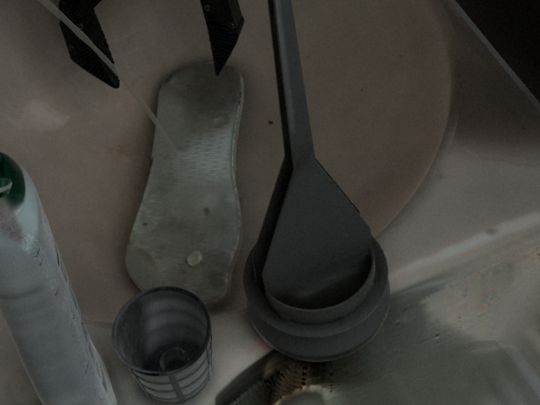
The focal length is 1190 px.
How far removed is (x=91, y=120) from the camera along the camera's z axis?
1.144 meters

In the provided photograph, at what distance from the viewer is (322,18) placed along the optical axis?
111.5 centimetres

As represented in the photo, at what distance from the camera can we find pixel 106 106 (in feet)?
3.776

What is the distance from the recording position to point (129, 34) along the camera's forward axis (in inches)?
45.51

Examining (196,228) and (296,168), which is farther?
(196,228)

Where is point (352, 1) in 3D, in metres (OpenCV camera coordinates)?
(0.075, -0.183, 1.089)

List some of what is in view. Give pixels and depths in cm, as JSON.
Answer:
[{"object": "white cleaner bottle", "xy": [74, 362], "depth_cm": 71.8}, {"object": "grey mesh filter cup", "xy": [170, 355], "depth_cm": 81.2}]

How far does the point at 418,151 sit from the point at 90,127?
0.336 meters

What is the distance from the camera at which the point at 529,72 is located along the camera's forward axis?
7.084ft

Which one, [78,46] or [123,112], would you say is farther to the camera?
[123,112]

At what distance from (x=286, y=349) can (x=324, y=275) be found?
0.056 m

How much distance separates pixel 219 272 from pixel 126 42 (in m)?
0.279

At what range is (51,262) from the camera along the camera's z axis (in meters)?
0.643

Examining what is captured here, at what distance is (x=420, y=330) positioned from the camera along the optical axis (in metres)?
0.853

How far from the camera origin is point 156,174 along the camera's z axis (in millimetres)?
1086

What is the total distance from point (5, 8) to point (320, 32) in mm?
292

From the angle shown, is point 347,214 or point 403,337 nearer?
point 347,214

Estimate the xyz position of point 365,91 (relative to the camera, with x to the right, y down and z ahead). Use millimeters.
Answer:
(86, -100, 1082)
